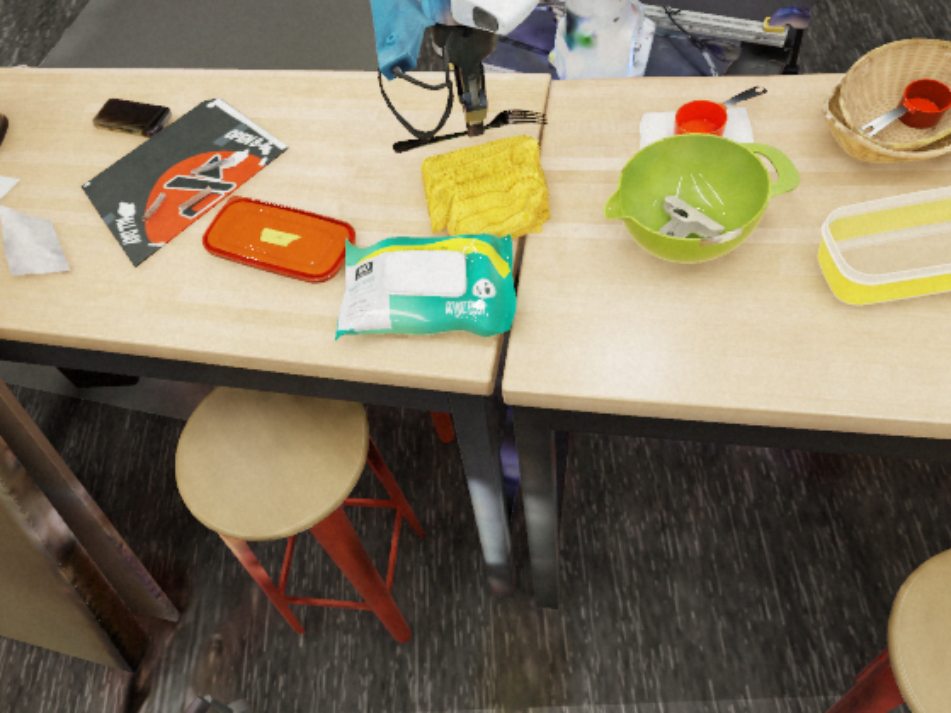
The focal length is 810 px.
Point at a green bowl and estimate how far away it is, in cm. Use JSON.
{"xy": [662, 165], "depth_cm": 111.0}
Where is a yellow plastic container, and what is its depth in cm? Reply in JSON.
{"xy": [917, 230], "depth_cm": 103.8}
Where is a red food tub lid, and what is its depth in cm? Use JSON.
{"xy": [322, 242], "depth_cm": 118.8}
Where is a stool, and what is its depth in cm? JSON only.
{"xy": [324, 448], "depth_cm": 134.1}
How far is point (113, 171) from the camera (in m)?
1.351
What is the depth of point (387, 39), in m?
0.883
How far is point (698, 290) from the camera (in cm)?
105.5
